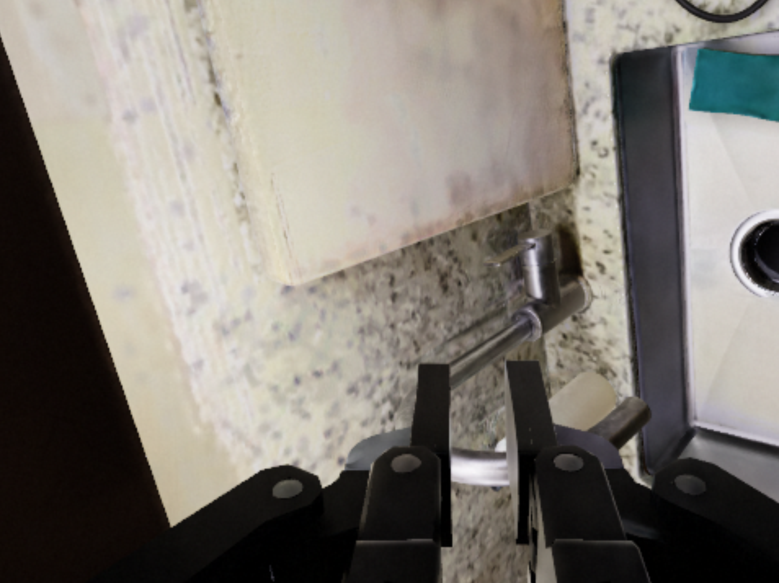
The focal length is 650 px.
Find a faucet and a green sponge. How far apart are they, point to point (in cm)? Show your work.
Faucet: at (565, 298), depth: about 74.4 cm
Green sponge: at (768, 75), depth: about 69.2 cm
Difference in the image plane: about 31.7 cm
Depth difference = 74.4 - 69.2 = 5.2 cm
Distance = sqrt(difference in the image plane^2 + depth difference^2) = sqrt(31.7^2 + 5.2^2) = 32.1 cm
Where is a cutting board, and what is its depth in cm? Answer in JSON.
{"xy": [369, 90], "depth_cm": 52.4}
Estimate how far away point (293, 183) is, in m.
0.491
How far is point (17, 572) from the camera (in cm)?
14.5
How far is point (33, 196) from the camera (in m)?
0.140
